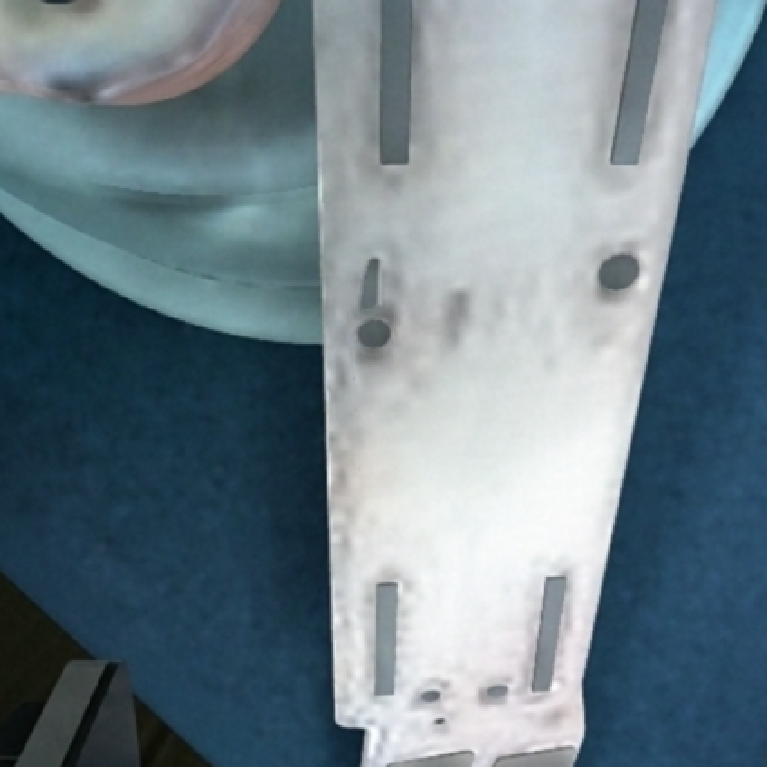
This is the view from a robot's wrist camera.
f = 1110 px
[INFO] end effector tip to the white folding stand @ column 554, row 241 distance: 0.083 m
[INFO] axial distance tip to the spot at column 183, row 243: 0.102 m
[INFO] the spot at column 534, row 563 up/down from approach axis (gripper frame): down: 0.030 m
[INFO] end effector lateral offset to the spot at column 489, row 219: right: 0.008 m
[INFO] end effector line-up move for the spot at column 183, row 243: left: 0.054 m; up: 0.039 m
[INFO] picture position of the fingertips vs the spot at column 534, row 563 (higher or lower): lower
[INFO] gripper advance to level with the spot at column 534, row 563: 0.088 m
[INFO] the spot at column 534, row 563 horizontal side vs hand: right
